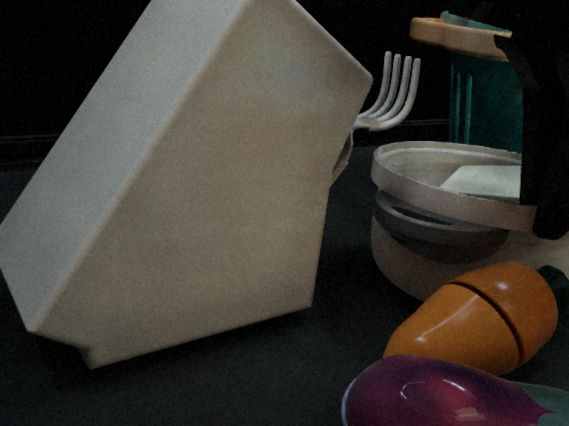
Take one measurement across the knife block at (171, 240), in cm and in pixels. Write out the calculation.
Real size ~ 14.1 cm
Edges: (87, 366), (318, 22)
Apparent size = sqrt((318 - 87)**2 + (366 - 22)**2) = 414 px
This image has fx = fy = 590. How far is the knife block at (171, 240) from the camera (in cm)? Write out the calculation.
Depth = focal length * real size / apparent size = 590 * 14.1 / 414 = 20.1 cm
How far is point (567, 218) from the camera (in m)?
0.231
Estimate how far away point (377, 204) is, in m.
0.252
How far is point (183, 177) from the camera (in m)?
0.196
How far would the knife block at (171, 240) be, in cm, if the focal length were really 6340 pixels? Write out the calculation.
Depth = focal length * real size / apparent size = 6340 * 14.1 / 414 = 215.9 cm
